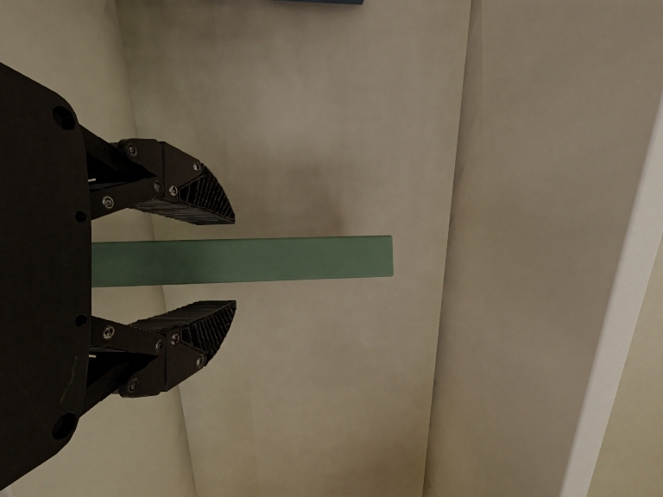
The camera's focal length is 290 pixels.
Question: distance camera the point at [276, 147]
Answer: Roughly 31.4 centimeters.

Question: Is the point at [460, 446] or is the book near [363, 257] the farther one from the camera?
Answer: The point at [460, 446].

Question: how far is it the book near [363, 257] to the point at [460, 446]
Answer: Roughly 32.0 centimeters.

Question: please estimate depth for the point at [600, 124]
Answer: Roughly 17.2 centimeters.

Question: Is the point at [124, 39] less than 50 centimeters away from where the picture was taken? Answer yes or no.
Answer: Yes.

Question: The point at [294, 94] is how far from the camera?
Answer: Roughly 30.3 centimeters.

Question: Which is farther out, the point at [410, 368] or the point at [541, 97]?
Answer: The point at [410, 368].

